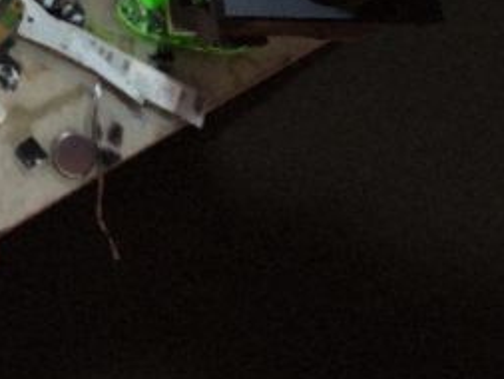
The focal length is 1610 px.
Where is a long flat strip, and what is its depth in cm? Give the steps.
Pixel: (100, 64)
Edge pixels: (71, 42), (143, 99)
Apparent size = √((143 − 71)² + (99 − 42)²) = 92 px
True size ≈ 4.0 cm
Distance = focal length × true size ÷ apparent size = 1610 × 4.0 ÷ 92 = 70.0 cm
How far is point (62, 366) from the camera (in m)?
1.439
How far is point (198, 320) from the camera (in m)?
1.514
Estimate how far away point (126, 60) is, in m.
0.702
